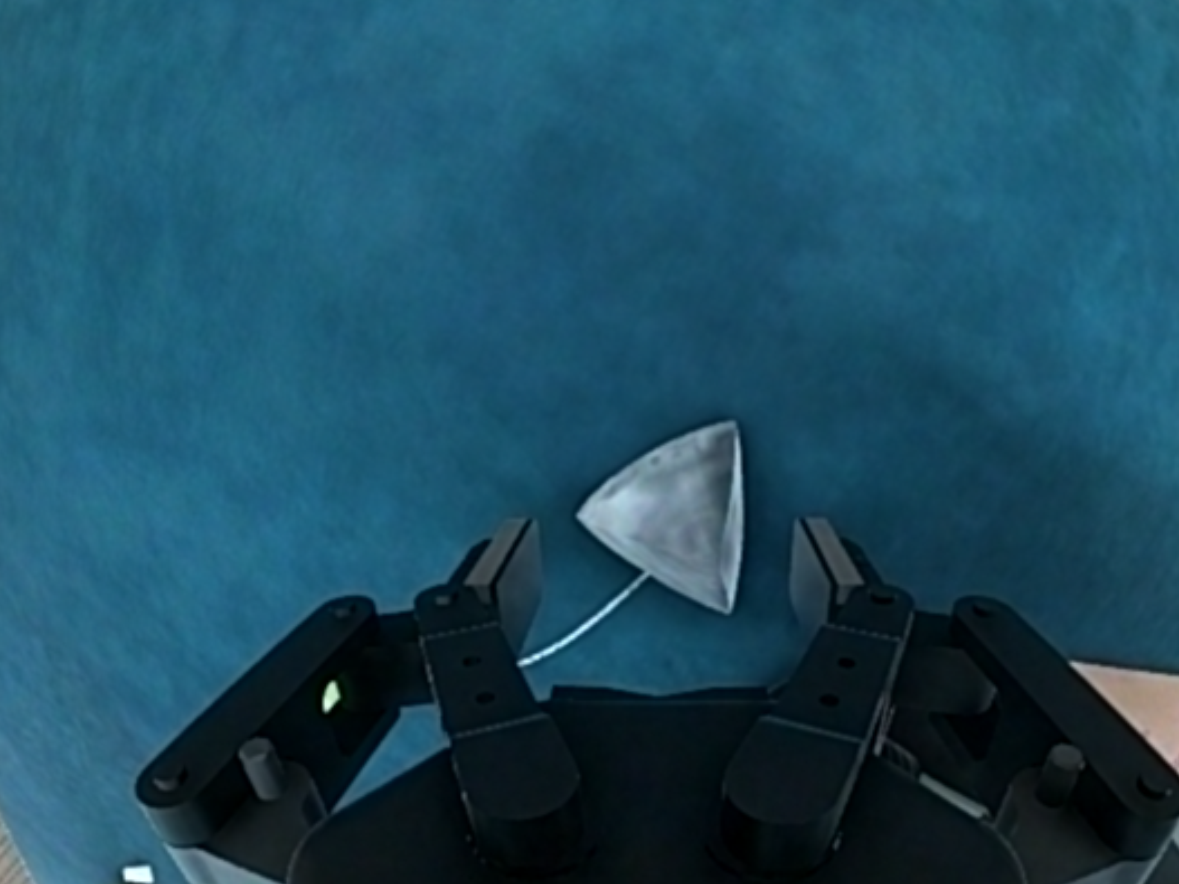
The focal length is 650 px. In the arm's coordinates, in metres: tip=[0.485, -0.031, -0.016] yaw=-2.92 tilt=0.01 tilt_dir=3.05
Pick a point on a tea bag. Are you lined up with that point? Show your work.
Tea bag: pixel (672, 486)
Where the gripper would land: (666, 552)
Gap right in the image ≈ 0.002 m
Gap up in the image ≈ 0.013 m
Image right, in the arm's axes = (cos(yaw), sin(yaw)) = (cos(-2.92), sin(-2.92)) = (-0.976, -0.220)
Image up, in the arm's axes = (-sin(yaw), cos(yaw)) = (0.220, -0.976)
Move = gap right · image right + gap up · image up = 0.002 · (-0.976, -0.220) + 0.013 · (0.220, -0.976) = (0.001, -0.013) m
Target = tip + move = (0.485, -0.031) + (0.001, -0.013) = (0.486, -0.044) m
Length of the move = √(0.001² + (-0.013)²) = 0.013 m
Lined up (within 0.02 m)? 0.013 < 0.02, so yes
